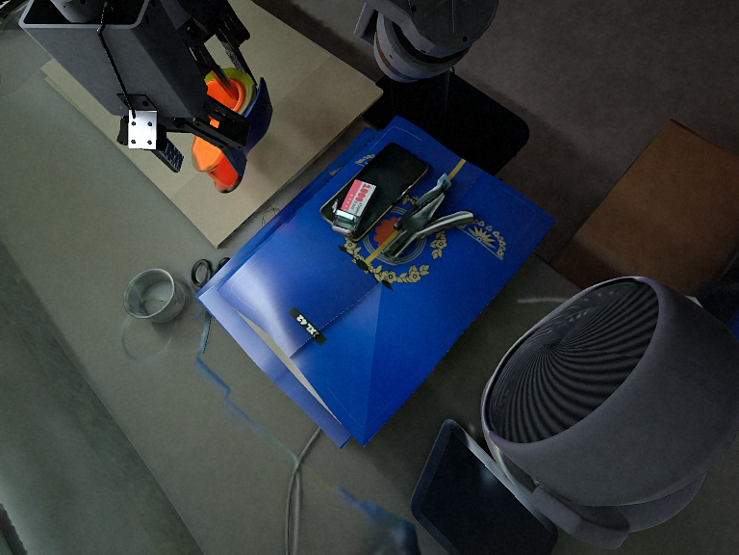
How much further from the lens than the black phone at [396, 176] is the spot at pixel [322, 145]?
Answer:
By about 10.9 centimetres.
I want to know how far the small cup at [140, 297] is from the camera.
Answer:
62.0 centimetres, roughly.
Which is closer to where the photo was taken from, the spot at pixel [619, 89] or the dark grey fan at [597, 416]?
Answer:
The dark grey fan at [597, 416].
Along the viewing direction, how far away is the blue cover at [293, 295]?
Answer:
Maybe 51.9 centimetres.
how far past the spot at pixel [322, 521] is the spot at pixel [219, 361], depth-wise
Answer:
Depth difference is 8.2 centimetres.
